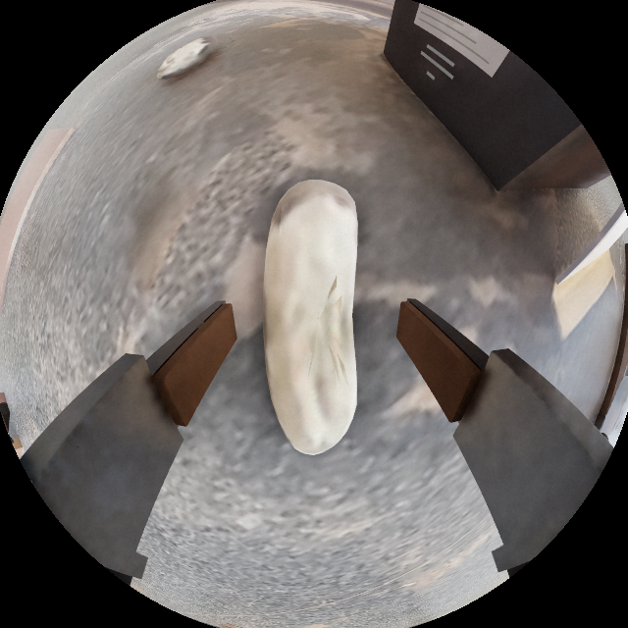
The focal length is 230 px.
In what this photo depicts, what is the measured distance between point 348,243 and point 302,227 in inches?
0.72

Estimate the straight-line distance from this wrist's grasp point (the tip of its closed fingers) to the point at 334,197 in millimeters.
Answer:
50

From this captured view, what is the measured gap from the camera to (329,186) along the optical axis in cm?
8.5

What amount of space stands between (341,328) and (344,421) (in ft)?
0.119

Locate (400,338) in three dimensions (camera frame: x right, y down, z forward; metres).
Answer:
(0.032, 0.009, 0.080)

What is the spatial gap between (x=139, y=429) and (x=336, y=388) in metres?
0.060

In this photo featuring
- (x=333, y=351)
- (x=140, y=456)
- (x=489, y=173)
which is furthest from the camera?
(x=489, y=173)

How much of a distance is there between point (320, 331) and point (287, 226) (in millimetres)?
41

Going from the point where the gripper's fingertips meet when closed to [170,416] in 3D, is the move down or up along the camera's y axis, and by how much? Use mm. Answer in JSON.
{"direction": "down", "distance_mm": 21}

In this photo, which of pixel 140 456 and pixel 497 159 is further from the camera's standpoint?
pixel 497 159

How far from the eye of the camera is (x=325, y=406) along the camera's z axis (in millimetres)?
75

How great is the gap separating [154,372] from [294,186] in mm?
87

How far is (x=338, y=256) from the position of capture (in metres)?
0.077

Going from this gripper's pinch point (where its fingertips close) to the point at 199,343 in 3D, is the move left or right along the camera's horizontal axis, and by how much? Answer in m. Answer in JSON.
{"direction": "left", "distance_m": 0.031}

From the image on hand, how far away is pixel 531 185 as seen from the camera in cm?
9.6

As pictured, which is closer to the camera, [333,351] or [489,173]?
[333,351]

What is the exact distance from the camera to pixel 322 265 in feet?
0.250

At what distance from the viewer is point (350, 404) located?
78 millimetres

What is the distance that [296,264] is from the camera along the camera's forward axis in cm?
7.7

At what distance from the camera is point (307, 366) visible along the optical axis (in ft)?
0.248

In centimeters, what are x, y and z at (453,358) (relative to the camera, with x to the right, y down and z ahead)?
(3.2, 1.0, 4.5)

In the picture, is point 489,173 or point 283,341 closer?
point 283,341

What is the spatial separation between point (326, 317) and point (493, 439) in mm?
60

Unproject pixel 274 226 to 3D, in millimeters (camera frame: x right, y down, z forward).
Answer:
(-16, -34, 83)

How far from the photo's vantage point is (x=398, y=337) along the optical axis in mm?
82

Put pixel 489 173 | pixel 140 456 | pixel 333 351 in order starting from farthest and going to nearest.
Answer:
1. pixel 489 173
2. pixel 333 351
3. pixel 140 456

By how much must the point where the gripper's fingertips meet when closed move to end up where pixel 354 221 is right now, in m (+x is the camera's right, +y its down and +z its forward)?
(0.015, -0.039, 0.001)
